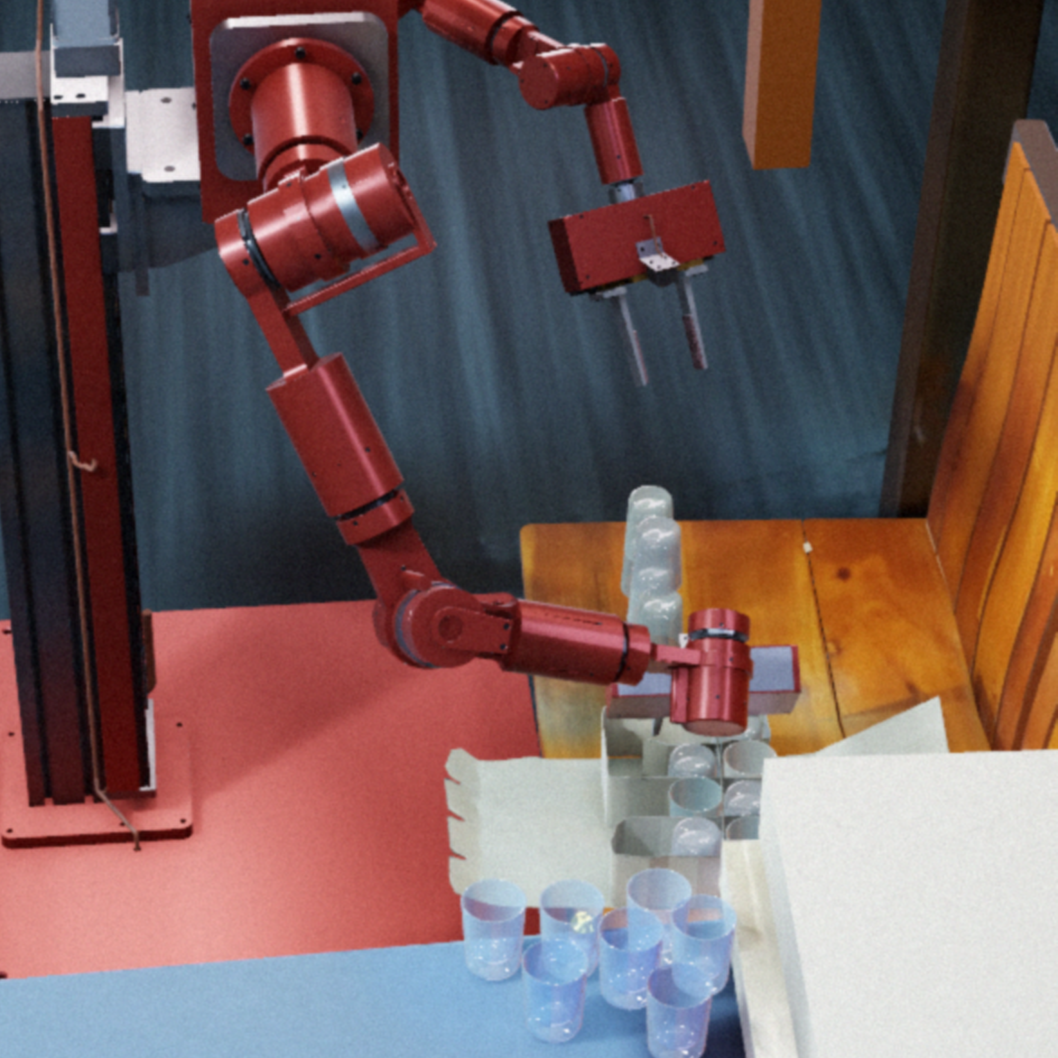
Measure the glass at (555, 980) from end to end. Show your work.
Real size ≈ 7.7 cm
Opposite edges: (555, 938), (555, 1043)
Size in the image = 1043 - 938 = 105 px
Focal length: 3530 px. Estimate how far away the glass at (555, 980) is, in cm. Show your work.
Distance from the camera = focal length × real size / size in the image = 3530 × 7.7 / 105 = 258.9 cm
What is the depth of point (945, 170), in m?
3.730
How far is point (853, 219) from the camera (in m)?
4.884
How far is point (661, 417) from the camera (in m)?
4.518
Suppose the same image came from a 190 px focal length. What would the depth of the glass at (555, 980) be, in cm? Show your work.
Distance from the camera = focal length × real size / size in the image = 190 × 7.7 / 105 = 13.9 cm
